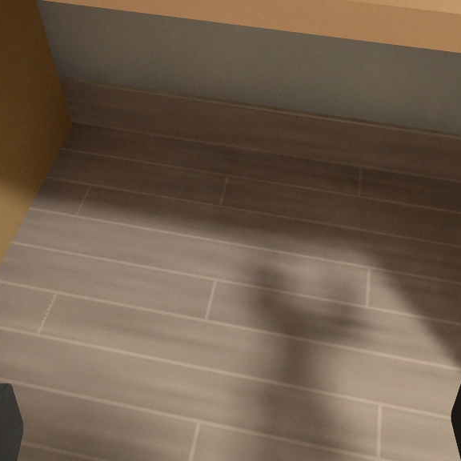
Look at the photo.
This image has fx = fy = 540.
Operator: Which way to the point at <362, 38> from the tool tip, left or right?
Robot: Right
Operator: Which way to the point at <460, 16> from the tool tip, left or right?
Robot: Right
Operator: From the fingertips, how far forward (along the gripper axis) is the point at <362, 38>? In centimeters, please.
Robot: 17.7 cm
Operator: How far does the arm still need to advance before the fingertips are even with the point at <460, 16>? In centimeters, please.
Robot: 16.4 cm
